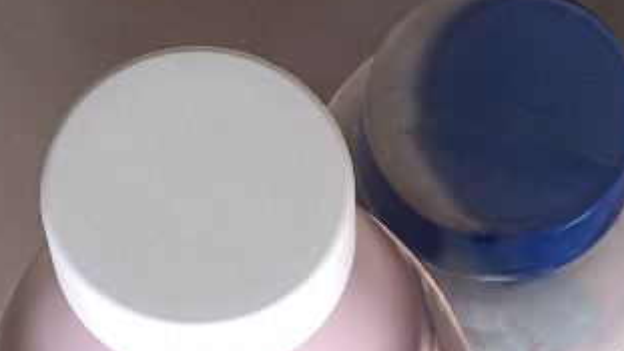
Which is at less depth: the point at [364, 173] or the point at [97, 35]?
The point at [364, 173], by the look of it.
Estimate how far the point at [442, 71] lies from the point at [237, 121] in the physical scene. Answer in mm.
Roughly 182 millimetres.
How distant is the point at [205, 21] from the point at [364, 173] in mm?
About 104 millimetres, straight-line.
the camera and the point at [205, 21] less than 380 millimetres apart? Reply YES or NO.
NO
